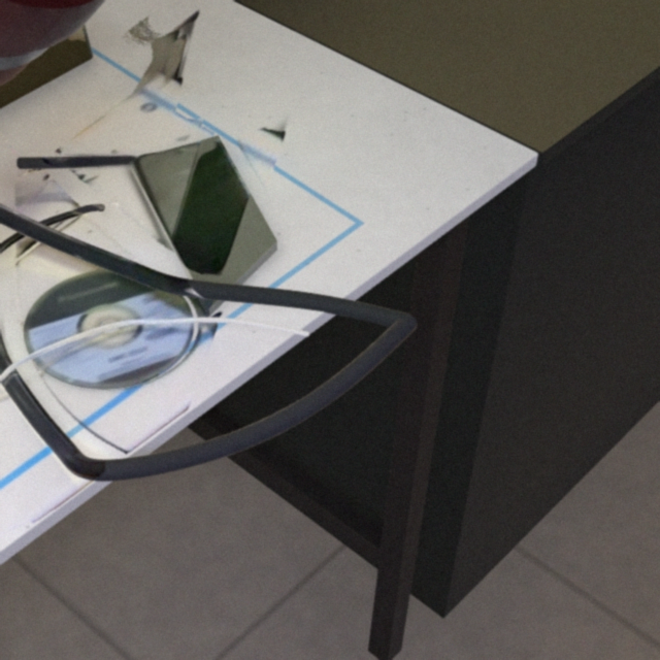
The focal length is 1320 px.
Depth order question: does the green grey slab seen at x=209, y=227 come after the spot at x=284, y=466 going away from the camera? Answer yes or no. No.
Judging from the image, how far is the green grey slab seen at x=209, y=227 from the spot at x=85, y=33? 0.26 meters.
I'd like the distance from the camera to the spot at x=85, y=33. 1.15 meters.
Calculate the distance from the spot at x=284, y=466 to the spot at x=394, y=582. 0.19 meters.
how far between the spot at x=408, y=487 and the spot at x=314, y=496 0.19 meters.
camera to the spot at x=218, y=165 longer than camera to the spot at x=394, y=582? Answer yes or no. No.
Give the depth of the spot at x=408, y=487 relative to the camera. 1.36 meters.
Depth of the spot at x=304, y=483 from the viewer? 1.54 meters.
